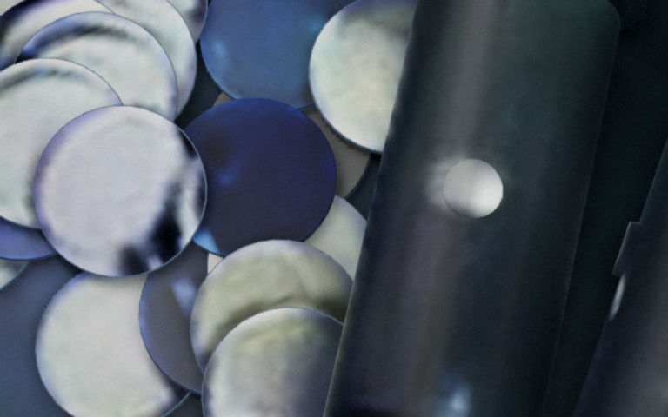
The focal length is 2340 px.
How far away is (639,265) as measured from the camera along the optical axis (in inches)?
20.42

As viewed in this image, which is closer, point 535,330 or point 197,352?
point 535,330

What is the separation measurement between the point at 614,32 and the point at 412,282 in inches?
3.14

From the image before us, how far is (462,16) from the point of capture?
523 millimetres

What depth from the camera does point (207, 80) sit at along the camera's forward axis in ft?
1.902

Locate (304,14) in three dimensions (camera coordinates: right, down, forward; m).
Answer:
(-0.007, -0.048, 0.579)

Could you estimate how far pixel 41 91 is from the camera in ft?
1.845

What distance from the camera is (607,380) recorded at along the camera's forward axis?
50.9 centimetres

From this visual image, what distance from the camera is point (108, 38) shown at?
0.567 meters

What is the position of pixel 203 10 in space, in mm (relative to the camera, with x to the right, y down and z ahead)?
(-32, -49, 578)

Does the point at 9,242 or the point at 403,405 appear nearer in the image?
the point at 403,405

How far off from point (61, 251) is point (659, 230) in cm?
14.2

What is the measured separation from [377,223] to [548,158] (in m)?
0.040

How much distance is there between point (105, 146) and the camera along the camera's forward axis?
55.8cm

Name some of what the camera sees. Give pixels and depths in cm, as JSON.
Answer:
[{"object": "shiny disc", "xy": [143, 166], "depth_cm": 55.8}]

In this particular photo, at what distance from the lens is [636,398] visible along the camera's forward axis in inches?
19.73

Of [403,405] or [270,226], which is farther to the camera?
[270,226]

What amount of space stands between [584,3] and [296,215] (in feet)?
0.287
